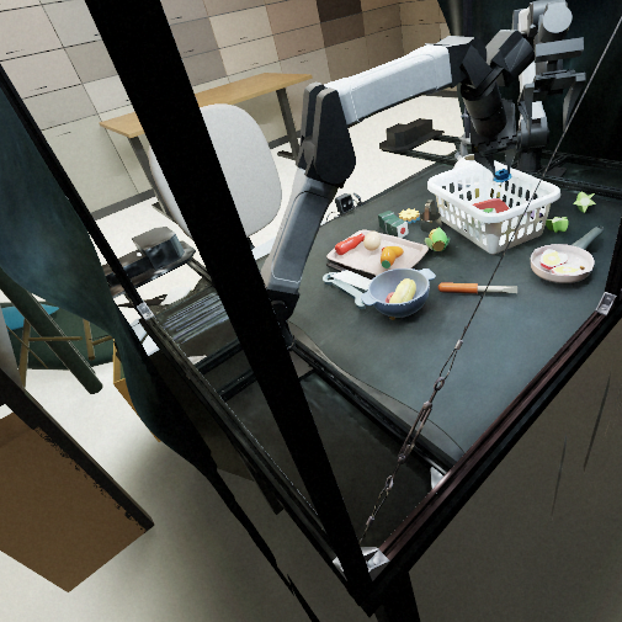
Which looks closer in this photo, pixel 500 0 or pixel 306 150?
pixel 306 150

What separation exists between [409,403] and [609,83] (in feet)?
3.45

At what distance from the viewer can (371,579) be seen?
0.46 m

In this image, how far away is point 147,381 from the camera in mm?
872

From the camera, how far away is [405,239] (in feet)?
3.38

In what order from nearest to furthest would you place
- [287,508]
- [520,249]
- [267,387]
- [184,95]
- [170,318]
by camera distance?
[184,95] → [267,387] → [287,508] → [520,249] → [170,318]

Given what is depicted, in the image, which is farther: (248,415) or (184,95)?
(248,415)

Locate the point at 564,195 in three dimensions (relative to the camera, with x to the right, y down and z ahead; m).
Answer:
(0.670, -0.304, 1.020)

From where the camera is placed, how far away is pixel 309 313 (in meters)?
0.89

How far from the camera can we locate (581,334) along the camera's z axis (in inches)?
25.59

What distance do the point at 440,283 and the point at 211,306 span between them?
1.704ft

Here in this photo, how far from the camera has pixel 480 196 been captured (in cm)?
106.3

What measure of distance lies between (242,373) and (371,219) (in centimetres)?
60.1

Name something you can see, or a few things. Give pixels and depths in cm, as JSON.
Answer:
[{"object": "blue grey pot", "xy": [376, 294], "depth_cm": 84.6}, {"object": "frying pan", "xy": [574, 258], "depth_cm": 80.5}, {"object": "white plastic basket", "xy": [493, 229], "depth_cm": 84.2}]

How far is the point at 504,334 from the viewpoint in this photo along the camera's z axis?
0.71 m

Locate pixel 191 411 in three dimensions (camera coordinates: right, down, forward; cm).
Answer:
(-34.1, 29.7, 130.9)

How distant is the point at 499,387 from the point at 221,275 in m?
0.56

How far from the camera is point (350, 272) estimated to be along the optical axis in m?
0.96
